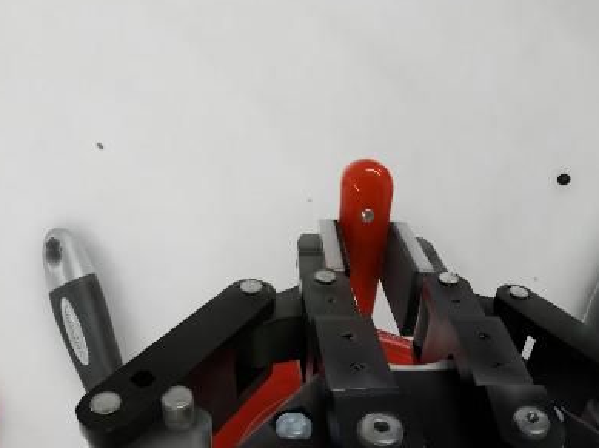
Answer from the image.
Looking at this photo, is the black serving spoon at pixel (70, 287) farther from the camera than pixel (11, 23)? Reply YES or NO.
NO
Looking at this photo, is pixel (578, 347) farther from the camera than pixel (94, 174)? Reply YES or NO.
NO
Looking at this photo, is pixel (431, 260) farther from the camera than pixel (251, 125)? Reply YES or NO.
NO
Looking at this photo, is pixel (187, 365) farther from the camera than pixel (592, 168)? Reply YES or NO.
NO
What's the spatial distance between the black serving spoon at pixel (70, 287) and pixel (94, 174)? Give it in centimetres.
6.9 centimetres
